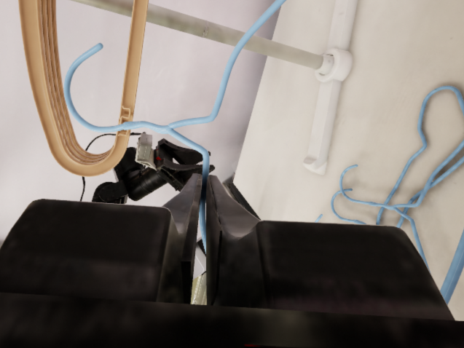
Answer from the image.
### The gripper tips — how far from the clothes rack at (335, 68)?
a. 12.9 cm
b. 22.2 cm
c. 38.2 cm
c

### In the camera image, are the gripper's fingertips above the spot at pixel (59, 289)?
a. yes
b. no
a

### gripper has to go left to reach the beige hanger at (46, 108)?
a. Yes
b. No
a

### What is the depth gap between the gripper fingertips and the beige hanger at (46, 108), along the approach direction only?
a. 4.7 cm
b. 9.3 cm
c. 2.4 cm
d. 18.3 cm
b

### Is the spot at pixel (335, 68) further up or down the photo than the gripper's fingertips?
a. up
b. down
a

